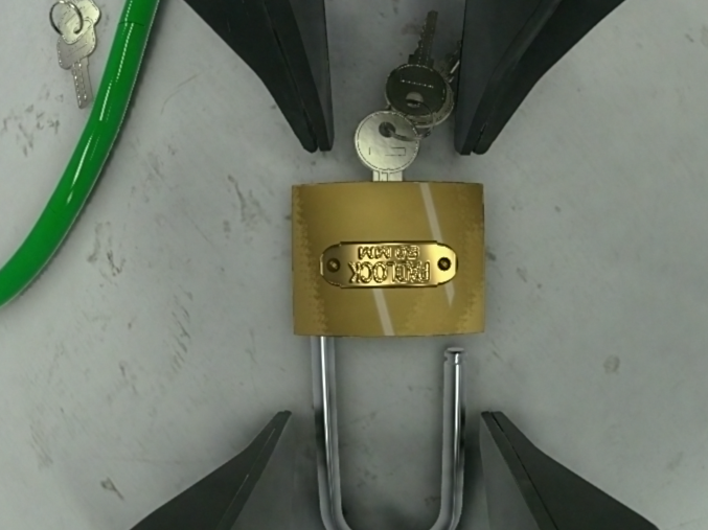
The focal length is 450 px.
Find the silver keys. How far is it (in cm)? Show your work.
Pixel: (372, 147)
Edge pixels: (384, 82), (443, 120)
Size in pixels = sqrt((443 - 384)^2 + (120 - 82)^2) = 70 px
Actual size: about 2.2 cm
Depth = focal length * actual size / size in pixels = 450 * 2.2 / 70 = 14.1 cm
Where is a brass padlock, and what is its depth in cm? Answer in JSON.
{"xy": [431, 244], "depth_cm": 12.8}
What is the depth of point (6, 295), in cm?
13.2
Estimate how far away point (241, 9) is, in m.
0.07
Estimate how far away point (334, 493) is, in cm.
13.4
